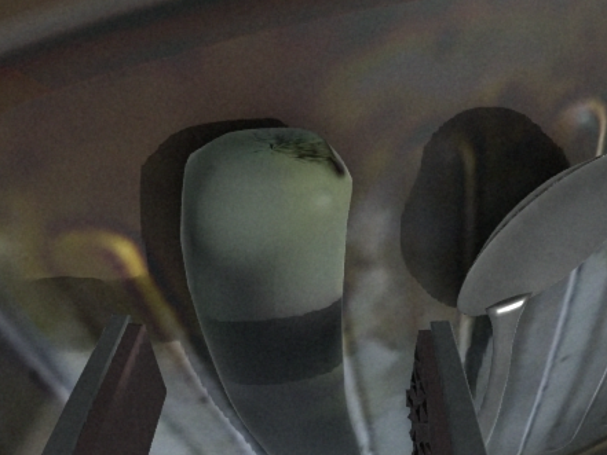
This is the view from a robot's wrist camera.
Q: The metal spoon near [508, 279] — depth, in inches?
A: about 5.0 inches
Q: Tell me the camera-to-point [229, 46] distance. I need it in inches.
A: about 3.0 inches
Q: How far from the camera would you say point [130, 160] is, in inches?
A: about 3.4 inches
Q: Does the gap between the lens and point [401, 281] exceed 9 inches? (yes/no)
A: no
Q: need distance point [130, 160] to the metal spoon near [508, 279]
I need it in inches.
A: about 3.7 inches
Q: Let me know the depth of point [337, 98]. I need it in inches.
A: about 3.4 inches
